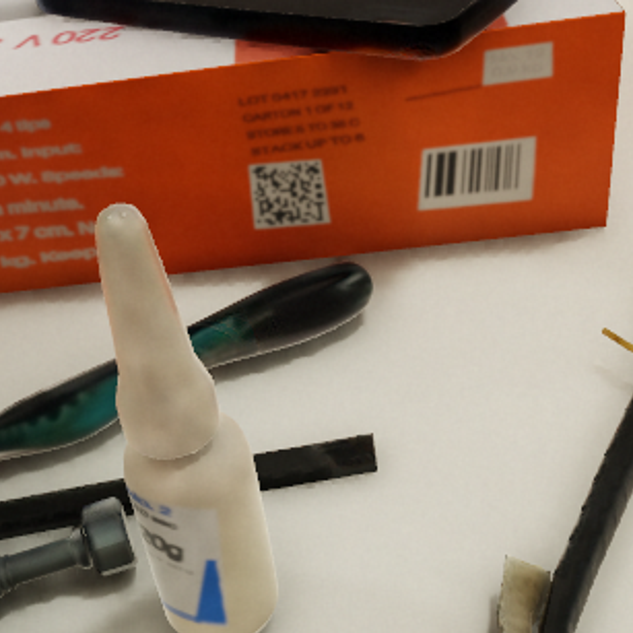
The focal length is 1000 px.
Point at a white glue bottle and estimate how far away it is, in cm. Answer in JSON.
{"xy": [190, 557], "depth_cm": 20.5}
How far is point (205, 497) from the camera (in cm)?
19.6
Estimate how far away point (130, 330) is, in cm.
17.9
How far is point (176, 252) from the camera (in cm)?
34.3
